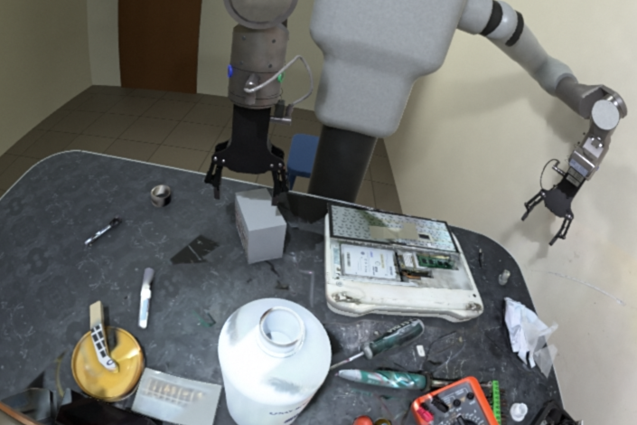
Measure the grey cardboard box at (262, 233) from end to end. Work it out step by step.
Real span ≈ 11.4 cm
Edges: (254, 190), (268, 259)
Apparent span = √((268 − 254)² + (259 − 190)²) = 70 px
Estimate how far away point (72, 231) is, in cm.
45.3
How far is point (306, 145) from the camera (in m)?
1.370
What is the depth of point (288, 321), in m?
0.219
